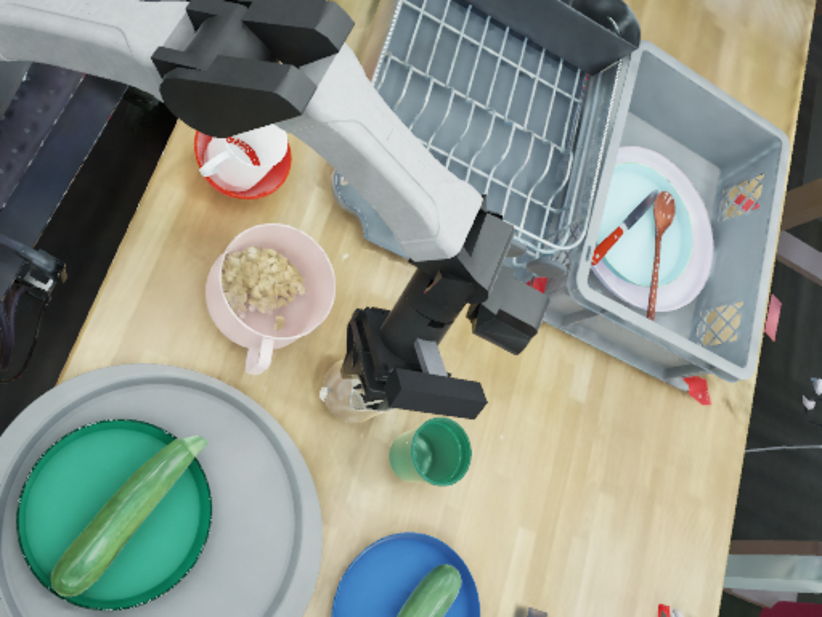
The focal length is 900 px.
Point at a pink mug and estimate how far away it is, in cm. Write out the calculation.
Position in the image: (318, 286)
Edge pixels: (218, 329), (320, 245)
Apparent size = √((320 − 218)² + (329 − 245)²) = 132 px
True size ≈ 14.1 cm
Distance from the camera = focal length × true size / apparent size = 900 × 14.1 / 132 = 96.1 cm
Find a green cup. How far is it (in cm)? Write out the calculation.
Position in the image: (450, 457)
Edge pixels: (388, 452), (471, 452)
Apparent size = 471 − 388 = 83 px
True size ≈ 9.8 cm
Distance from the camera = focal length × true size / apparent size = 900 × 9.8 / 83 = 106.3 cm
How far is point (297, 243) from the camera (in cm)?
99.0
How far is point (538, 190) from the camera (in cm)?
120.6
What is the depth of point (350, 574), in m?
0.999
